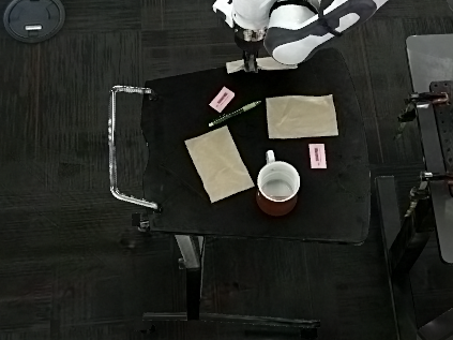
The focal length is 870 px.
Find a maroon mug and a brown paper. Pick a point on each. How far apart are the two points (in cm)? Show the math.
Maroon mug: pixel (269, 176), depth ≈ 194.3 cm
Brown paper: pixel (282, 122), depth ≈ 204.5 cm
Gap across the image ≈ 12.2 cm
Depth gap = 204.5 - 194.3 = 10.2 cm
Total distance = √(gap across the image² + depth gap²) = √(12.2² + 10.2²) = 15.9 cm
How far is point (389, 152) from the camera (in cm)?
312.6
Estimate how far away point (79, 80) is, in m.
3.21
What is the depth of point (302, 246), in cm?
294.5
